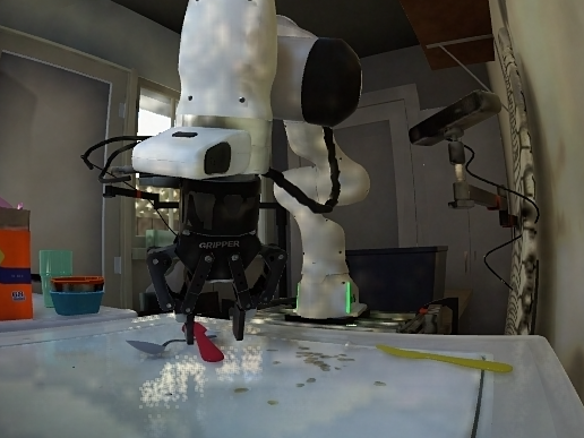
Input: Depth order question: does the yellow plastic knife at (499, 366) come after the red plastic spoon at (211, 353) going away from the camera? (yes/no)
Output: No.
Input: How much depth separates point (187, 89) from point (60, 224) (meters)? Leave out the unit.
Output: 1.12
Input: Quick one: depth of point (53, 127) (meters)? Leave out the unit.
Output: 1.40
